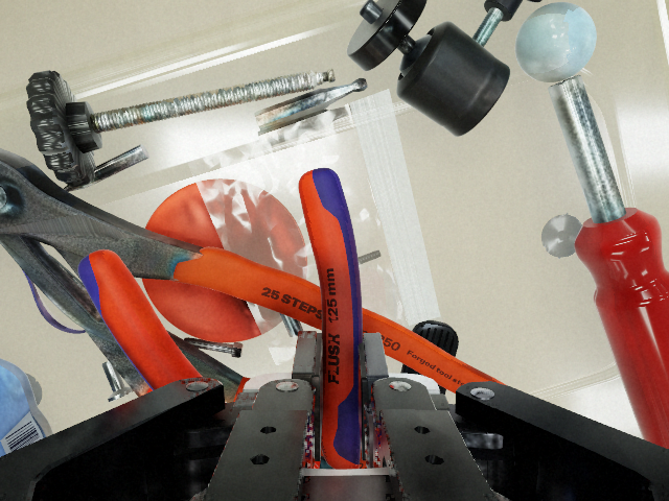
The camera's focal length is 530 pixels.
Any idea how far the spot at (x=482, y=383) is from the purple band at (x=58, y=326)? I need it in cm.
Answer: The vector from the spot at (x=482, y=383) to the purple band at (x=58, y=326) has a length of 16 cm.
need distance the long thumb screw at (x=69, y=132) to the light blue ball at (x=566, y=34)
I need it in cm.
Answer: In the real scene, the long thumb screw at (x=69, y=132) and the light blue ball at (x=566, y=34) are separated by 16 cm, point to point.
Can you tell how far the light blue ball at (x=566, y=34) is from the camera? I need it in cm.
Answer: In this image, the depth of the light blue ball at (x=566, y=34) is roughly 17 cm.
